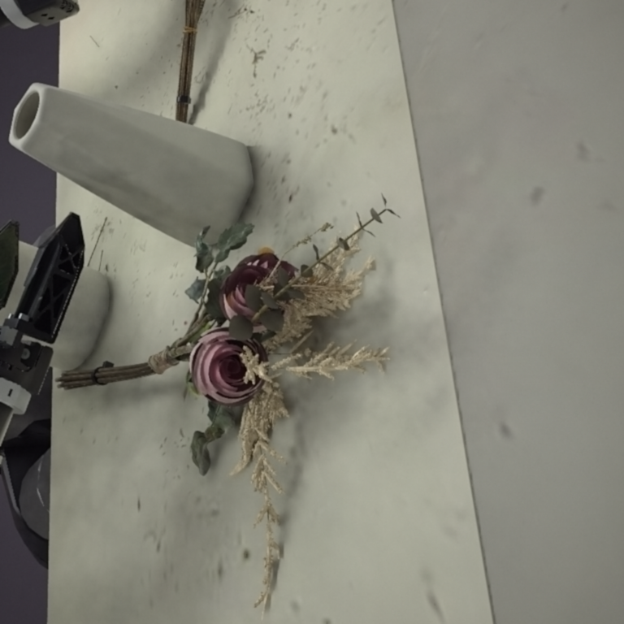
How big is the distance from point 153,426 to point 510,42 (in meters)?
0.341

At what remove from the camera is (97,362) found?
103.7 cm

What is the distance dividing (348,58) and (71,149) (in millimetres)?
174

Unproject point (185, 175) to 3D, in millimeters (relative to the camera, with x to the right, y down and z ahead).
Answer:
(-77, -83, 916)

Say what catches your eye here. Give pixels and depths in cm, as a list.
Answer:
- white vase [168,188]: 91.4 cm
- pink flower bouquet [236,370]: 80.9 cm

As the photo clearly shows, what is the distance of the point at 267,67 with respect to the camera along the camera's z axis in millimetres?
972

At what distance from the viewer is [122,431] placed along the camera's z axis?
3.209 ft

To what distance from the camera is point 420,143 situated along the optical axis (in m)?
0.813

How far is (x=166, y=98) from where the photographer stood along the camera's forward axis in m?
1.078

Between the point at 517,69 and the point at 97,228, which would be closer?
the point at 517,69

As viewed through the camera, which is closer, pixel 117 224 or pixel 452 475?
pixel 452 475

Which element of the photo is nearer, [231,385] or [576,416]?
[576,416]

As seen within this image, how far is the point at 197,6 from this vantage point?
103.0 centimetres

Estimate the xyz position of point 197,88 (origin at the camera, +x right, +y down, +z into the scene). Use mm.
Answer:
(-80, -156, 1044)

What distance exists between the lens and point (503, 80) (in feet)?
2.531

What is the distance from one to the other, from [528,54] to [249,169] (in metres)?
0.239

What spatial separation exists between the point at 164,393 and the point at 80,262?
4.99 inches

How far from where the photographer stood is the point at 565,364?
67.1 cm
